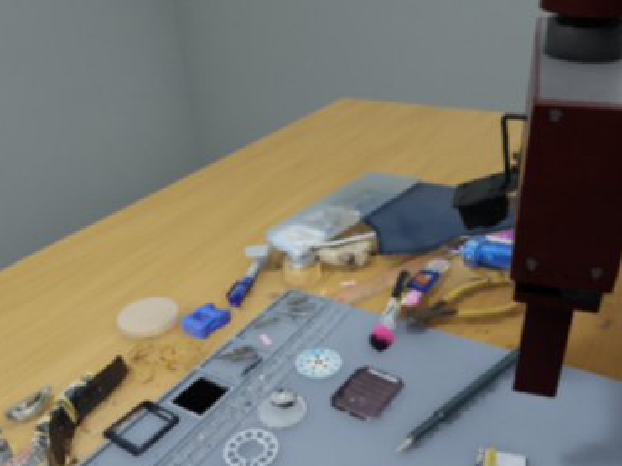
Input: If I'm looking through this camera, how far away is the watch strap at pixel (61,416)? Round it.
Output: That's 46 cm.
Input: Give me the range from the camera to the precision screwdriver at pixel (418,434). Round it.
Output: 43 cm.
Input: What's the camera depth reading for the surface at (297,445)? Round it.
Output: Looks like 44 cm.
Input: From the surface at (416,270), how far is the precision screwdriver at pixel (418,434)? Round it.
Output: Roughly 23 cm.
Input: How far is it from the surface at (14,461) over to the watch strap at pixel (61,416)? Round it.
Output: It comes to 5 cm.
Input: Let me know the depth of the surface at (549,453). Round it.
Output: 41 cm from the camera.
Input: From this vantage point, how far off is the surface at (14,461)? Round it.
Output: It's roughly 42 cm from the lens.
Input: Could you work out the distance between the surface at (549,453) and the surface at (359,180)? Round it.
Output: That's roughly 42 cm.
